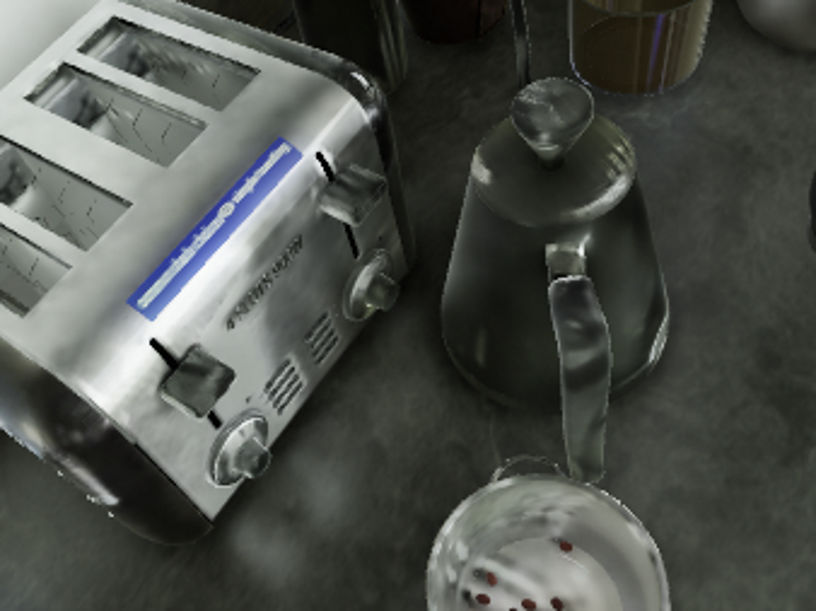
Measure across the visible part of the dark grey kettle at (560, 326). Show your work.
Actual size ≈ 14.2 cm
Edges: (444, 337), (670, 317)
Apparent size = sqrt((670 - 444)^2 + (337 - 317)^2) = 227 px
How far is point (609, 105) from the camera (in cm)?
68.7
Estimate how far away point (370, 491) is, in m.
0.551
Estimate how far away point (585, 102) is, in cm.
42.7
